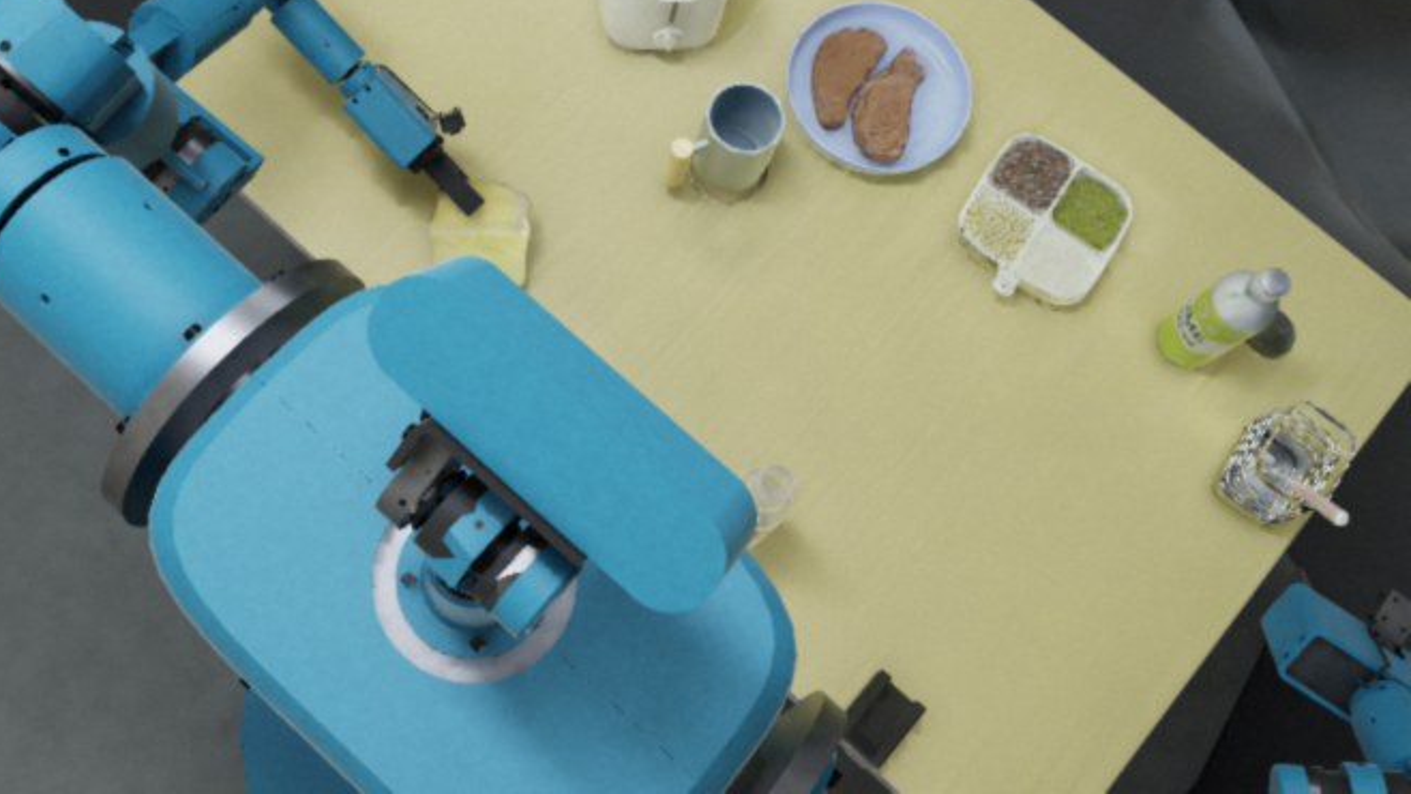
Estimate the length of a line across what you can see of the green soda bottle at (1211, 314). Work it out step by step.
Actual size ≈ 6.4 cm
Edge pixels: (1197, 294), (1233, 347)
Apparent size = √((1233 − 1197)² + (347 − 294)²) = 64 px
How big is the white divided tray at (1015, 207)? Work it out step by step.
Actual size ≈ 16.1 cm
Edge pixels: (976, 184), (1101, 268)
Apparent size = √((1101 − 976)² + (268 − 184)²) = 151 px
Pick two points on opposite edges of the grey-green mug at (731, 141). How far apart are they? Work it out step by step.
Actual size ≈ 12.1 cm
Edge pixels: (701, 178), (771, 94)
Apparent size = √((771 − 701)² + (178 − 94)²) = 109 px
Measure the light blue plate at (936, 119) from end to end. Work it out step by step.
Actual size ≈ 20.4 cm
Edge pixels: (787, 86), (971, 86)
Apparent size = 971 − 787 = 184 px
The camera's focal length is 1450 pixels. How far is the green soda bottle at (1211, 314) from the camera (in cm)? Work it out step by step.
Depth = focal length × actual size ÷ apparent size = 1450 × 6.4 ÷ 64 = 145.0 cm
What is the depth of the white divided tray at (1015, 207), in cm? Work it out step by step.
Depth = focal length × actual size ÷ apparent size = 1450 × 16.1 ÷ 151 = 154.6 cm
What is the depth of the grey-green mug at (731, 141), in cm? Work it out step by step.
Depth = focal length × actual size ÷ apparent size = 1450 × 12.1 ÷ 109 = 161.0 cm
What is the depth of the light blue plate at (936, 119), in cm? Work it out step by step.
Depth = focal length × actual size ÷ apparent size = 1450 × 20.4 ÷ 184 = 160.8 cm
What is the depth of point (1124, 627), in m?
1.471
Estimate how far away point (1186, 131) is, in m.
1.654
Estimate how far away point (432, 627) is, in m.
0.641
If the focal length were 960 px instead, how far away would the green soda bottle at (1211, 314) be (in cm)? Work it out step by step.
Depth = focal length × actual size ÷ apparent size = 960 × 6.4 ÷ 64 = 96.0 cm
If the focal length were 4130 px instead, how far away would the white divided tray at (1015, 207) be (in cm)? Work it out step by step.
Depth = focal length × actual size ÷ apparent size = 4130 × 16.1 ÷ 151 = 440.4 cm
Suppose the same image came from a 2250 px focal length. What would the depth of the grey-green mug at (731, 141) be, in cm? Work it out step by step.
Depth = focal length × actual size ÷ apparent size = 2250 × 12.1 ÷ 109 = 249.8 cm
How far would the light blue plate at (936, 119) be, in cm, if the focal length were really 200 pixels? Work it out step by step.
Depth = focal length × actual size ÷ apparent size = 200 × 20.4 ÷ 184 = 22.2 cm
